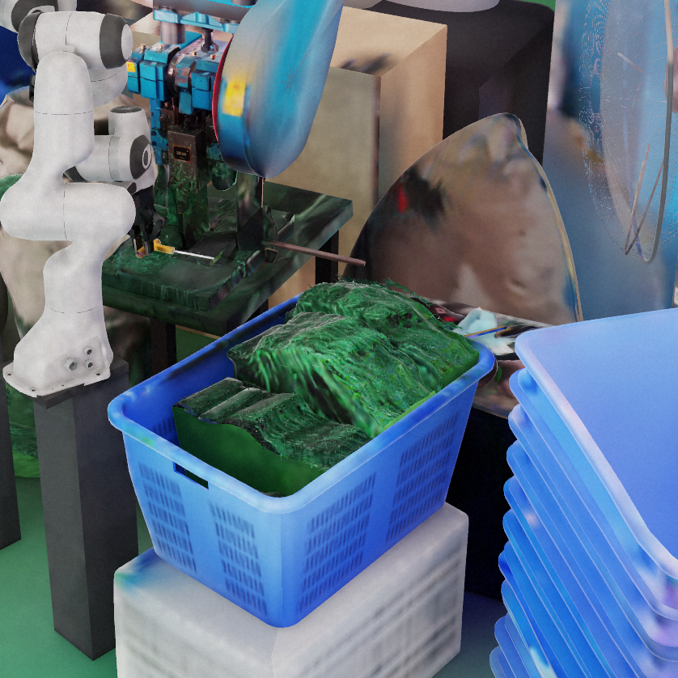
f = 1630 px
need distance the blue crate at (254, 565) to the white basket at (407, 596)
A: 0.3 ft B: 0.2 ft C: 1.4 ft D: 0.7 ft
C
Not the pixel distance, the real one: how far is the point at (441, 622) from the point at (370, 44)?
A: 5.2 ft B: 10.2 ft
A
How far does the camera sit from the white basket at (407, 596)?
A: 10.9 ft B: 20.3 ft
A
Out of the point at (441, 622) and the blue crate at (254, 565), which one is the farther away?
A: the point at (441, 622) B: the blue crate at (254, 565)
A
